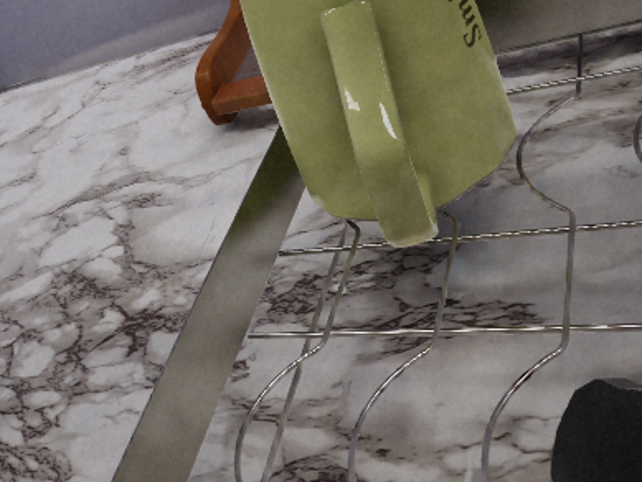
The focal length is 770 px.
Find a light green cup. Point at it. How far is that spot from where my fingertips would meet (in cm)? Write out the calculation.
Where the fingertips would meet: pixel (223, 372), depth ≈ 9.4 cm
Light green cup: pixel (317, 12), depth ≈ 23.7 cm
Forward = object depth − fingertip depth = 23.7 − 9.4 = 14.3 cm
Right of the fingertips ≈ 2.5 cm
Down from the fingertips ≈ -8.7 cm
Total distance = √(forward² + right² + down²) = √(14.3² + 2.5² + (-8.7)²) = 16.9 cm
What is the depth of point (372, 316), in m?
0.327
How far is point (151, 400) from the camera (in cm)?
23.0
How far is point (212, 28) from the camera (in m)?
0.694
